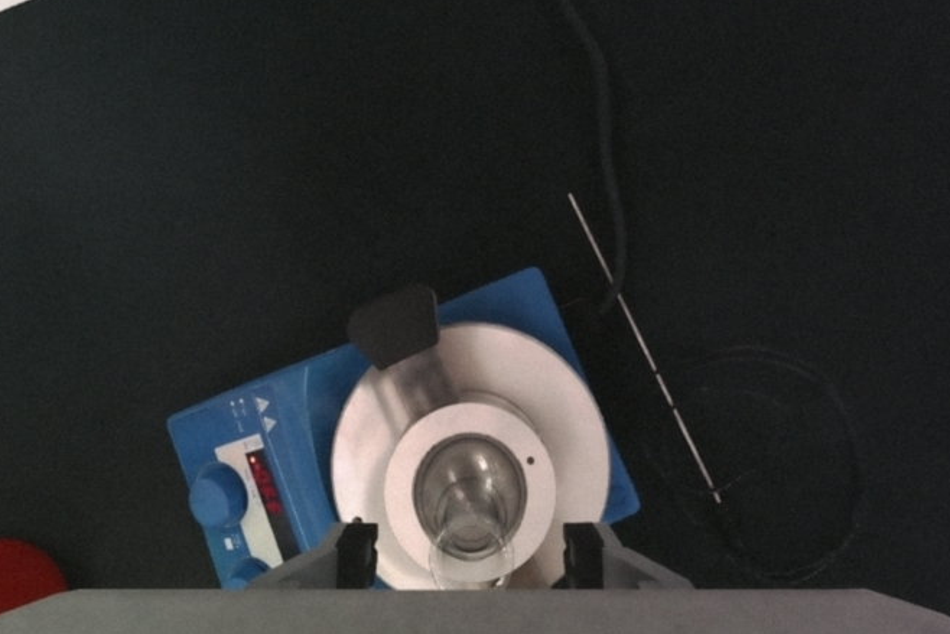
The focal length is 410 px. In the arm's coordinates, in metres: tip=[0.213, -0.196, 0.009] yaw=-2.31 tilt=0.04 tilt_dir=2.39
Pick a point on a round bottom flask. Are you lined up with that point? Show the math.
Round bottom flask: pixel (490, 484)
Spot straight below the gripper: (472, 461)
Error right in the picture ≈ 0.008 m
Error up in the picture ≈ 0.010 m (measured in the arm's xy plane; from this camera angle, the point appears below the landing spot)
Picture right, in the arm's axes = (cos(yaw), sin(yaw)) = (cos(-2.31), sin(-2.31)) = (-0.674, -0.739)
Picture up, in the arm's axes = (-sin(yaw), cos(yaw)) = (0.739, -0.674)
Move = error right * picture right + error up * picture up = 0.008 * (-0.674, -0.739) + 0.010 * (0.739, -0.674) = (0.002, -0.013) m
Goal = tip + move = (0.213, -0.196) + (0.002, -0.013) = (0.215, -0.209) m
Length of the move = sqrt(0.002^2 + (-0.013)^2) = 0.013 m
Lined up (within 0.02 m)? 0.013 < 0.02, so yes
